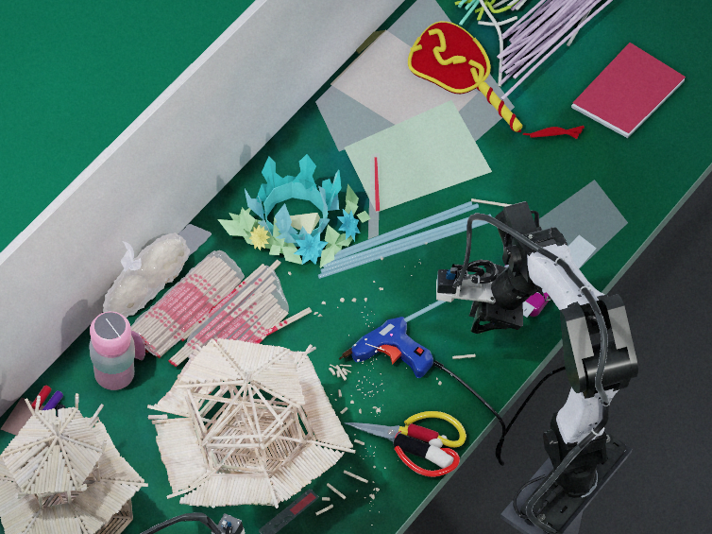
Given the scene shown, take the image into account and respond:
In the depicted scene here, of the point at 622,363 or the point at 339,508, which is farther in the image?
the point at 339,508

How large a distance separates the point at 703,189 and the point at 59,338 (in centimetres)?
164.5

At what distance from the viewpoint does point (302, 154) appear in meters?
4.601

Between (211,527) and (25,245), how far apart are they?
20.04 inches

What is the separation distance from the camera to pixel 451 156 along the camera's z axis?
4.605 metres

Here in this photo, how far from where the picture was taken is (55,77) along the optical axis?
4676 mm

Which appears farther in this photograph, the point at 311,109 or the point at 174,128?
the point at 311,109

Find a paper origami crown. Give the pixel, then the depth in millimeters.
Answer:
(282, 233), 4457 millimeters

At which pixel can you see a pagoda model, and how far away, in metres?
(103,497), 4.106 metres

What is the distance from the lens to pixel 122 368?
4.282 m

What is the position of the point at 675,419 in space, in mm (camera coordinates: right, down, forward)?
(608, 289, 5171)

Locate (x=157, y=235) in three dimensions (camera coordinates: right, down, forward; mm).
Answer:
(-324, -51, 4435)

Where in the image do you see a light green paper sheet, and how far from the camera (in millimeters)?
(447, 141), 4622 millimeters

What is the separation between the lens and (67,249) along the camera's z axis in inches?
164.34

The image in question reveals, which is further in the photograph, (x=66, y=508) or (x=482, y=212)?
(x=482, y=212)

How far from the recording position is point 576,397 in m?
4.024

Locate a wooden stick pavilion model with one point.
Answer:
(182,465)

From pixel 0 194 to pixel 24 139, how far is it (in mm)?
117

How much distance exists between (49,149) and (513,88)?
31.35 inches

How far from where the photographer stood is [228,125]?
4.433 metres

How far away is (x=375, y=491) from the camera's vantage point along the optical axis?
167.53 inches
